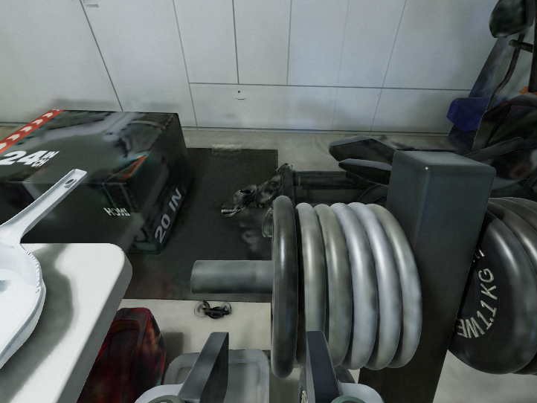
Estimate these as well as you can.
Tell me if the spot at (109, 324) is further right than the fingers. Yes or no?
No
Would the tool's pointing direction hit within 10 mm of the barbell plate at (286, 346)? Yes or no?
No
what depth is the barbell plate at (286, 346) at
151 mm
Could you tell me how far to the left or right the spot at (451, 311) is from the fingers?
139 mm to the right
From the camera's perspective on the wrist, up or down to point at the spot at (349, 211)?
Up
how far in front of the tool tip is the spot at (109, 324), along the approach
263 mm
